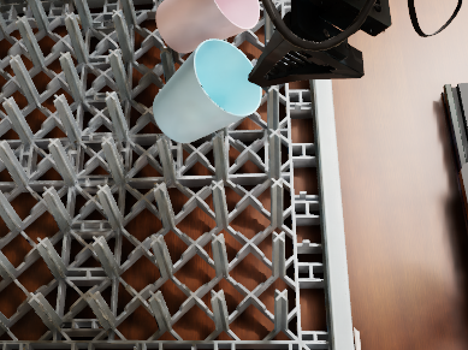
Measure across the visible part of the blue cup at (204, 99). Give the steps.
Physical size ≈ 10.2 cm
Opposite edges: (167, 137), (247, 57)
Size in pixels = √((247 − 167)² + (137 − 57)²) = 113 px
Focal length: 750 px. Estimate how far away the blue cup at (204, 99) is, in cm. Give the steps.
Distance from the camera = focal length × physical size ÷ size in pixels = 750 × 10.2 ÷ 113 = 67.7 cm
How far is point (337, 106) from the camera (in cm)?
80.5
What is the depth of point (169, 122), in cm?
68.7
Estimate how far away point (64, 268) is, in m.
0.733
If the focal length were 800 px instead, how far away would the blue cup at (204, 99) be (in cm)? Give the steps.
Distance from the camera = focal length × physical size ÷ size in pixels = 800 × 10.2 ÷ 113 = 72.2 cm
